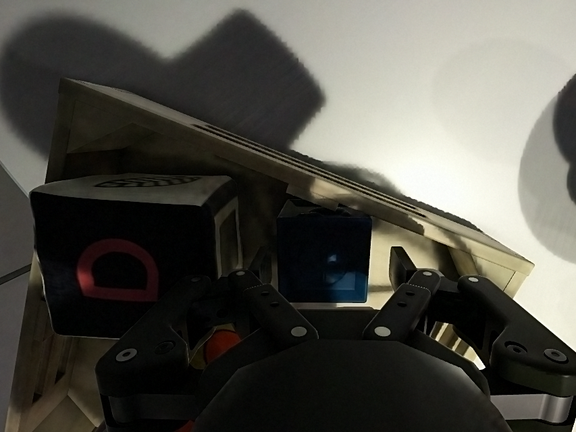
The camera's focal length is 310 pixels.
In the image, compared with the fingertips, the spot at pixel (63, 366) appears lower.
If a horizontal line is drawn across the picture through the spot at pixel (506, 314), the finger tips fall above it.
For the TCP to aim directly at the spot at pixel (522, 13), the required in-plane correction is 12.3 cm to the right and 15.0 cm up.
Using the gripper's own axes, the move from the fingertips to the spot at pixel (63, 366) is 21.7 cm to the left, 10.9 cm down and 2.7 cm forward.
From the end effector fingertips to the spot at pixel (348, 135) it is 8.6 cm.
